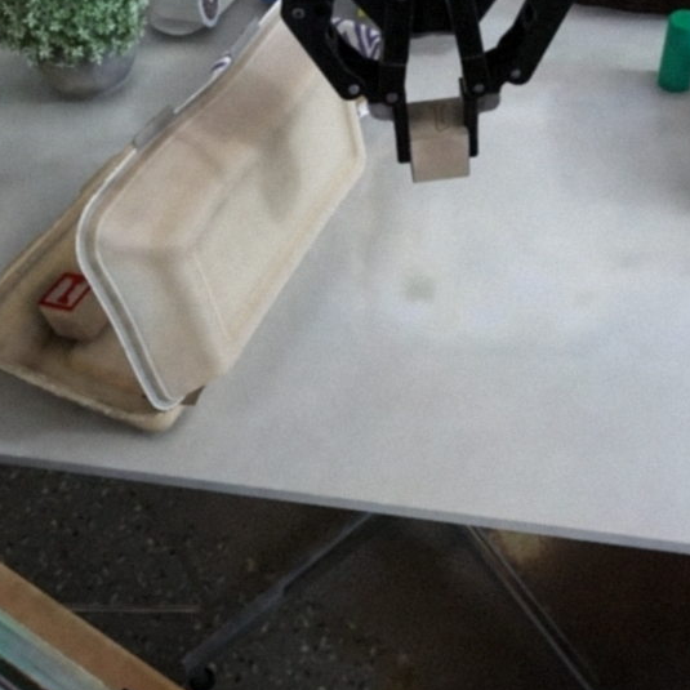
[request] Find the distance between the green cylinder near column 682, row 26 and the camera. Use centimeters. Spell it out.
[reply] Seventy-two centimetres.
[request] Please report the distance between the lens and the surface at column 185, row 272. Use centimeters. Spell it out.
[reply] Forty-seven centimetres.
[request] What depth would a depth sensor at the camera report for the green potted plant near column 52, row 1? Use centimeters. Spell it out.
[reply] Seventy-four centimetres.
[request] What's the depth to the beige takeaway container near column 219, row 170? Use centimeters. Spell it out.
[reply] Forty-nine centimetres.
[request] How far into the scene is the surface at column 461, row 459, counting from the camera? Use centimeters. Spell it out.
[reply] Fifty-seven centimetres.
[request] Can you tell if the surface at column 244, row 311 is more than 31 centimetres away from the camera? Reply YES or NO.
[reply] YES.
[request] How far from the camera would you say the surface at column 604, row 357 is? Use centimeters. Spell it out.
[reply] Sixty-one centimetres.
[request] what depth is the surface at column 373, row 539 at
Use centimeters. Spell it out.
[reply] One hundred thirty-five centimetres.
